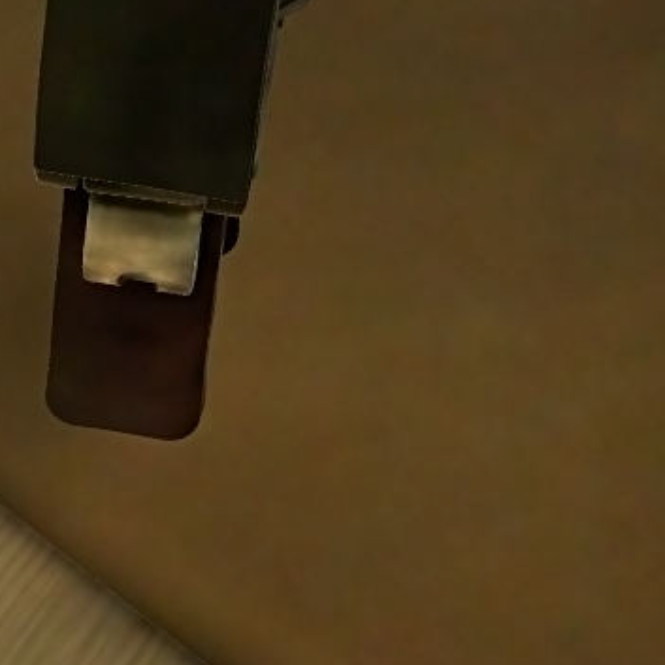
### Could you work out the distance between the surface at <588, 64> and the surface at <398, 396>? Round it.
10 cm.

### What distance separates the surface at <370, 302> from the camera? Round it.
56 cm.

### What's the range from the camera to the surface at <588, 64>? Round it.
51 cm.

### What's the camera depth reading for the surface at <159, 601>? Round it.
62 cm.

### Depth estimate for the surface at <70, 554>, please. Round it.
64 cm.

